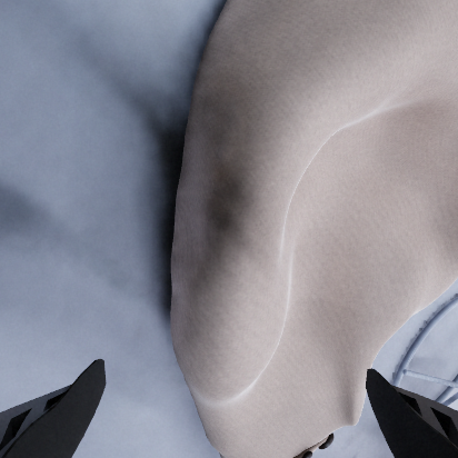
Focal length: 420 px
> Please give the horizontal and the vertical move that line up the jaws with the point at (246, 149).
right by 0.4 centimeters, then up by 5.3 centimeters
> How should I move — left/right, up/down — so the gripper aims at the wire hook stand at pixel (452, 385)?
right by 18.4 centimeters, then down by 15.2 centimeters
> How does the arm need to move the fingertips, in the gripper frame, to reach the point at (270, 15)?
right by 1.1 centimeters, then up by 9.2 centimeters, then forward by 4.8 centimeters
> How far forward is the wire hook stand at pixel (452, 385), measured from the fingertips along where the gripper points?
21.0 centimeters
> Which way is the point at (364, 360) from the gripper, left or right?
right
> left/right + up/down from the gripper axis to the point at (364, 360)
right by 7.0 centimeters, then down by 6.1 centimeters
